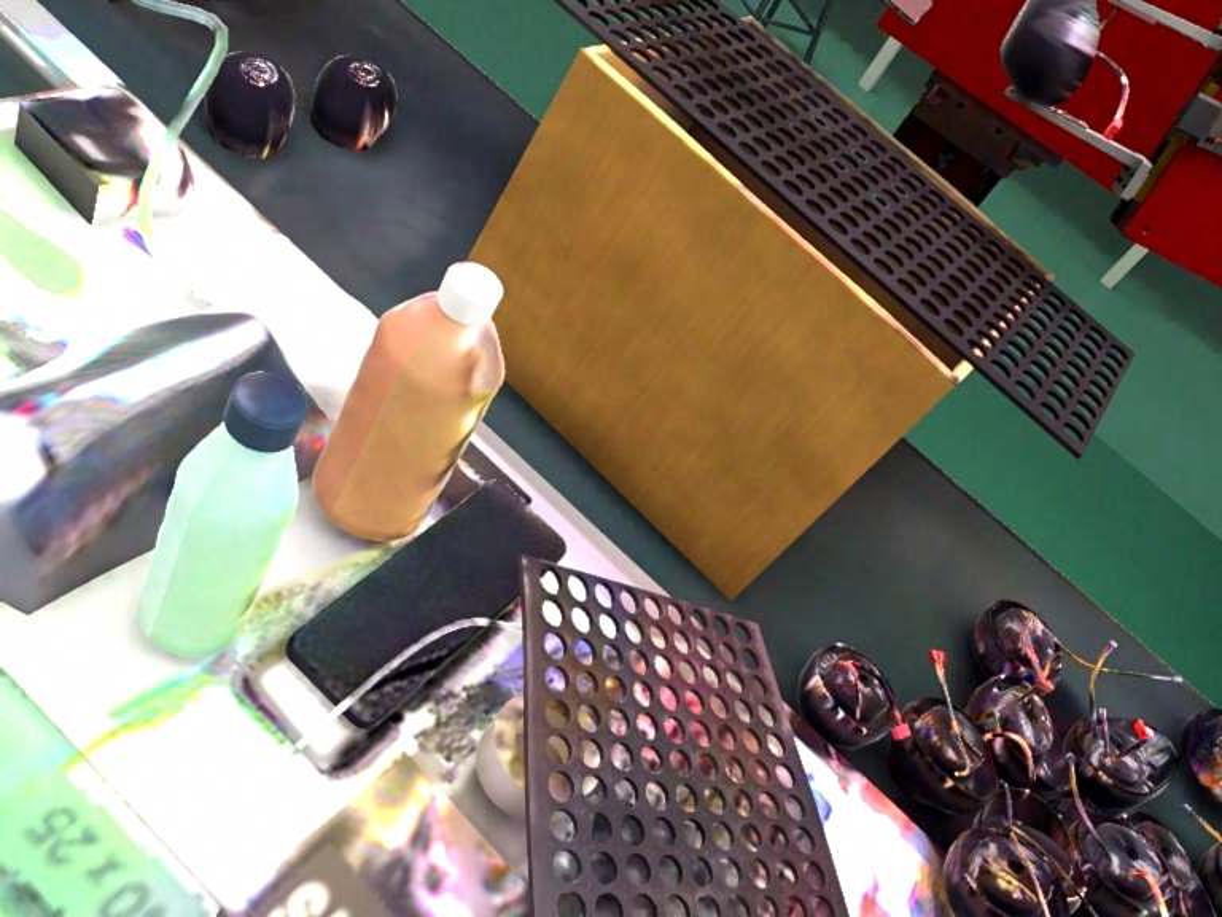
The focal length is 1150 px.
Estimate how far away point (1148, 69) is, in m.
1.063
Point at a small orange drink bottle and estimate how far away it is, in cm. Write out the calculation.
Location: (385, 479)
Edges: (356, 374), (477, 426)
Span in pixels = sqrt((477 - 356)^2 + (426 - 374)^2) = 132 px
Actual span ≈ 6.5 cm
Depth = focal length * actual span / span in pixels = 1150 * 6.5 / 132 = 56.6 cm
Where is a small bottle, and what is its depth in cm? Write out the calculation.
Location: (236, 542)
Edges: (171, 490), (283, 538)
Span in pixels = sqrt((283 - 171)^2 + (538 - 490)^2) = 122 px
Actual span ≈ 4.9 cm
Depth = focal length * actual span / span in pixels = 1150 * 4.9 / 122 = 46.2 cm
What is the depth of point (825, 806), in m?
0.660
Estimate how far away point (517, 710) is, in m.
0.578
